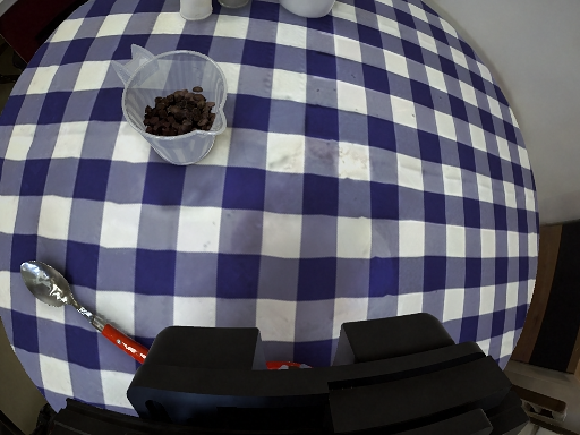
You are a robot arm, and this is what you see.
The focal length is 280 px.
Operator: Quick check: how far is the surface at (x=15, y=301) from the translucent container at (x=137, y=73)? Report lengths in centimeters.
Robot: 28
Operator: How far does the surface at (x=375, y=156) lie from the point of view of this shot? Report lengths in centimeters.
Robot: 32
Operator: Any idea how far the spoon at (x=51, y=293) is from the surface at (x=53, y=97)? Report lengths in centimeters.
Robot: 23
Operator: how far away is the translucent container at (x=137, y=73) from the camera in this shot
Report lengths in centimeters.
Robot: 18
